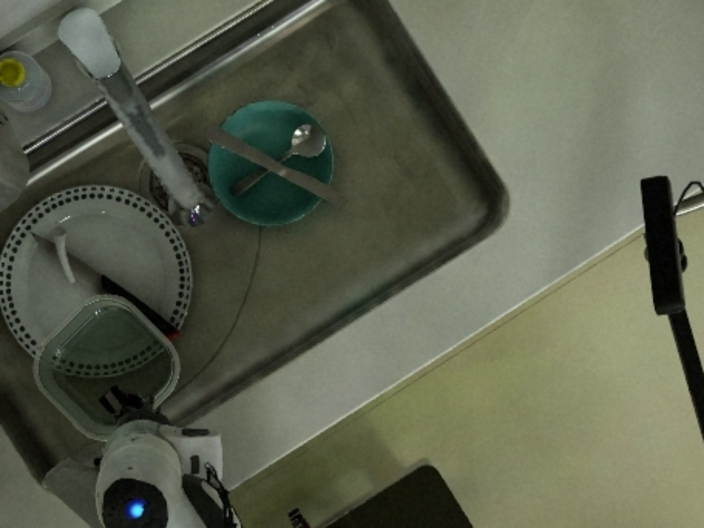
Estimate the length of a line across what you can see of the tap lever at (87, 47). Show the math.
Physical size ≈ 5.1 cm
Edges: (74, 57), (107, 32)
Size in pixels = √((107 − 74)² + (57 − 32)²) = 41 px
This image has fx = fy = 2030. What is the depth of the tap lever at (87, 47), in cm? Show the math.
Distance from the camera = focal length × physical size ÷ size in pixels = 2030 × 5.1 ÷ 41 = 252.5 cm
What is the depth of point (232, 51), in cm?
281.0
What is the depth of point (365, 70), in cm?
283.5
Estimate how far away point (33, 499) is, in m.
2.649
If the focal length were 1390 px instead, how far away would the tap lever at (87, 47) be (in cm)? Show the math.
Distance from the camera = focal length × physical size ÷ size in pixels = 1390 × 5.1 ÷ 41 = 172.9 cm
